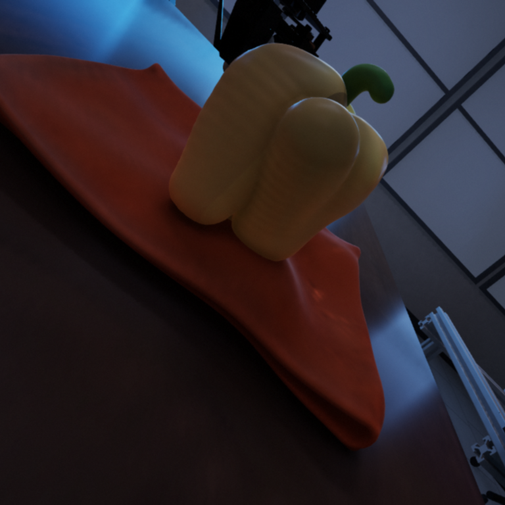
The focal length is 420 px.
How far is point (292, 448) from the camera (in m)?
0.106
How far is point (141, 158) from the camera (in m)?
0.132
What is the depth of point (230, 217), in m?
0.136
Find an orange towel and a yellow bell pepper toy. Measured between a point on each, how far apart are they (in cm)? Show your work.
Orange towel: pixel (290, 301), depth ≈ 12.8 cm
Yellow bell pepper toy: pixel (303, 124), depth ≈ 9.7 cm
Offset in the image plane ≈ 4.5 cm
Depth offset = 12.8 - 9.7 = 3.1 cm
Straight-line distance = √(offset in the image plane² + depth offset²) = √(4.5² + 3.1²) = 5.5 cm
